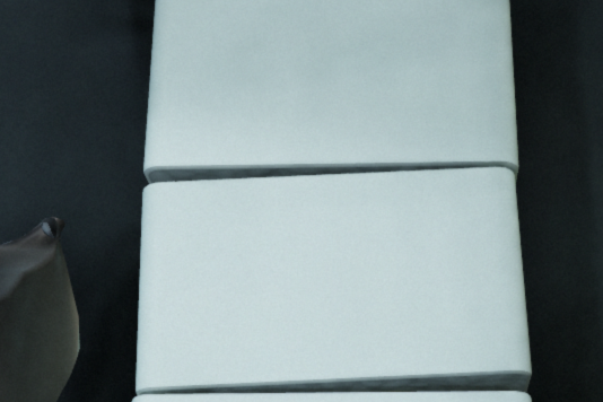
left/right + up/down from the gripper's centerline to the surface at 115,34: 3.6 centimetres to the left, 1.2 centimetres up.
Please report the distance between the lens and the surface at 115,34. 17.9 centimetres.
